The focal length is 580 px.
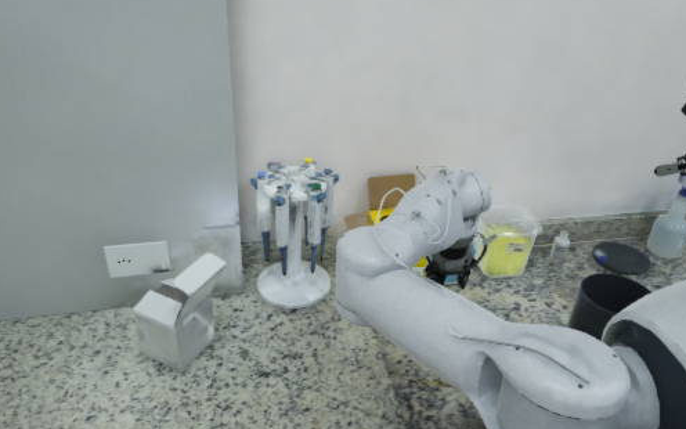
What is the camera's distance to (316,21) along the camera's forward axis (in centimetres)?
112.7

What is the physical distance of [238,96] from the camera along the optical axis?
117.5 centimetres

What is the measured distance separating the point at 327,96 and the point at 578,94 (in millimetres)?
592

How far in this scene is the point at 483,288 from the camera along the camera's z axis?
4.464 feet

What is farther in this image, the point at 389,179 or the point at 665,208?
the point at 665,208

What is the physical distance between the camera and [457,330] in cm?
62.3

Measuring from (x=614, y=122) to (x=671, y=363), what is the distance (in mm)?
982

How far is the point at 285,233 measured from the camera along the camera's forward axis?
114.3 cm

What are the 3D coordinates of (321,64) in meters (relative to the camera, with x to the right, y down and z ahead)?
(-0.043, -0.307, 1.174)

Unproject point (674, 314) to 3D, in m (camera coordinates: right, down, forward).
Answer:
(0.326, 0.098, 0.567)

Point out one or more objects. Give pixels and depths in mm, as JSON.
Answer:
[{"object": "hanging pipette", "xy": [264, 229], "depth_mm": 1200}, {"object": "open white carton", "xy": [198, 330], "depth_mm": 1093}, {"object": "spray bottle", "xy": [664, 237], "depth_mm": 1470}]

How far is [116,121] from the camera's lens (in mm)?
1021

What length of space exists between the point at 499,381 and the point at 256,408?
51.5 centimetres

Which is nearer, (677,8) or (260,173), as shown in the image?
(260,173)

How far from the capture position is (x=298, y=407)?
1.021 m

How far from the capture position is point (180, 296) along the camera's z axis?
1.149 meters

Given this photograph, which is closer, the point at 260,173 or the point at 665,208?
the point at 260,173

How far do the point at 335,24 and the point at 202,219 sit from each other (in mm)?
469
